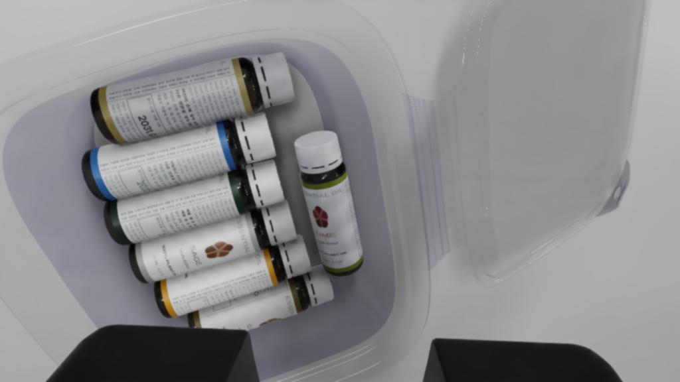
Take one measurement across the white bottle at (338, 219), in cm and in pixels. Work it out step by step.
Physical size ≈ 2.3 cm
Edge pixels: (312, 225), (355, 216)
Size in the image = √((355 - 312)² + (225 - 216)²) = 44 px
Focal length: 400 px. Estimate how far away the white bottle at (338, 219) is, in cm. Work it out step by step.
Distance = focal length · physical size / size in the image = 400 · 2.3 / 44 = 20.9 cm
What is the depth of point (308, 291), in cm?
22.3
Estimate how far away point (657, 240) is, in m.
0.32
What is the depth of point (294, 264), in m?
0.21
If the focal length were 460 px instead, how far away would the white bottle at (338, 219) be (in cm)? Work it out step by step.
Distance = focal length · physical size / size in the image = 460 · 2.3 / 44 = 24.0 cm
